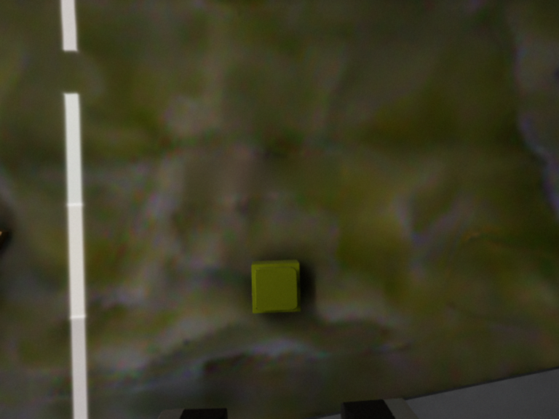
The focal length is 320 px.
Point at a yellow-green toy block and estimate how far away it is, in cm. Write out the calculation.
Location: (270, 278)
Edge pixels: (275, 260), (276, 312)
Span in the image = sqrt((276 - 275)^2 + (312 - 260)^2) = 52 px
Real span: about 1.7 cm
Distance = focal length * real span / span in the image = 320 * 1.7 / 52 = 10.5 cm
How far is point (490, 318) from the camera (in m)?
0.117
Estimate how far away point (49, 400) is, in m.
0.111
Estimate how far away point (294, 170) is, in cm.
11.7
